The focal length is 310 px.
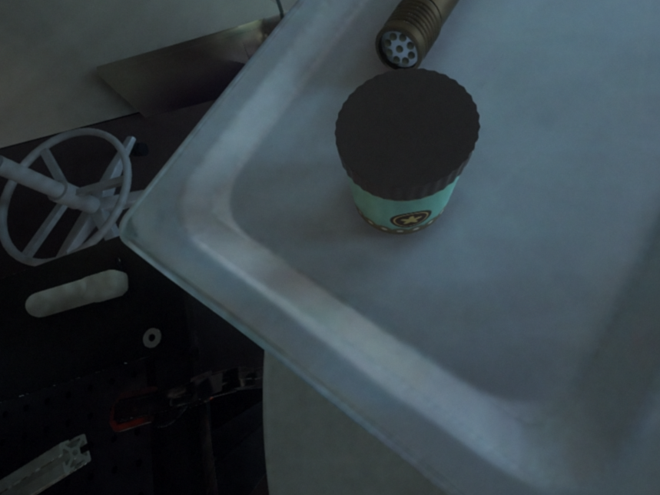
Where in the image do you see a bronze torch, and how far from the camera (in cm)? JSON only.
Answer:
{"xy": [416, 26], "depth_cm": 14.8}

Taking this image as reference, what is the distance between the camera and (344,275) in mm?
149

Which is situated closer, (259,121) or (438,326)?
(438,326)

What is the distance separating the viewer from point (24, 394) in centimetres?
32.7

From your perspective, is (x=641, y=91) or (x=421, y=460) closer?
(x=421, y=460)

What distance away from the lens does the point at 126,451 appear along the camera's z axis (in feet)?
0.944

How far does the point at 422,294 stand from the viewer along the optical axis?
0.140m

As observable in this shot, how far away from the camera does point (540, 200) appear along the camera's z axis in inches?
5.54

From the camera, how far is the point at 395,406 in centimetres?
12.4

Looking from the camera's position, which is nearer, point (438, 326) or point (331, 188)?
point (438, 326)

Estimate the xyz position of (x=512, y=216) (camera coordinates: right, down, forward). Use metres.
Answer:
(0.084, -0.015, 0.141)

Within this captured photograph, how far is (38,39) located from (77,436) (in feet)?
4.684

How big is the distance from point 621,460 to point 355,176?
0.135 metres

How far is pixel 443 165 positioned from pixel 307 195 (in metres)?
0.082

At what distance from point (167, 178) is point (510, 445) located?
205 millimetres

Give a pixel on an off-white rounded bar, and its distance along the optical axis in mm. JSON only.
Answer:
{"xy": [98, 284], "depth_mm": 323}

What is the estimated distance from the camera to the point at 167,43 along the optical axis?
1.133 m

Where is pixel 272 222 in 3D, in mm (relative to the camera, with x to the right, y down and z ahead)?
(-31, -14, 163)

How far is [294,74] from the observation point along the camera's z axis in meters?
0.184
